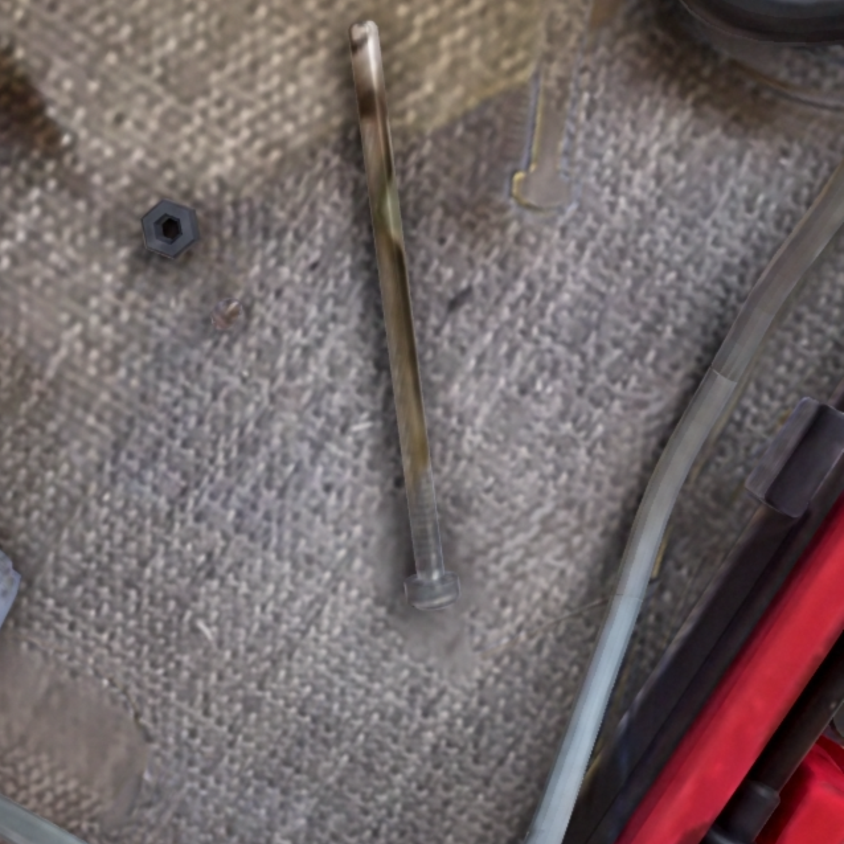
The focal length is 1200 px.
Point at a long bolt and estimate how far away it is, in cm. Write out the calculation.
Pixel: (375, 138)
Opposite edges: (361, 21), (435, 609)
Apparent size = √((435 - 361)² + (609 - 21)²) = 593 px
Real size ≈ 7.3 cm
Depth = focal length × real size / apparent size = 1200 × 7.3 / 593 = 14.8 cm
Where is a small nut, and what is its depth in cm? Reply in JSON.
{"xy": [180, 244], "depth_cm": 14.9}
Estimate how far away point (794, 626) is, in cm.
14.1
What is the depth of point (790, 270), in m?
0.140
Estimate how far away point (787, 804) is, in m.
0.149
